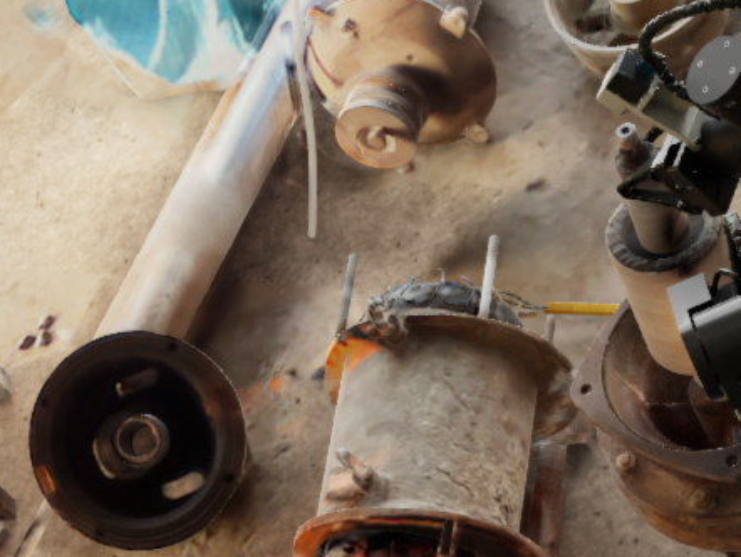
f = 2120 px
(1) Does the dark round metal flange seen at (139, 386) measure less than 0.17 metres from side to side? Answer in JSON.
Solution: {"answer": false}
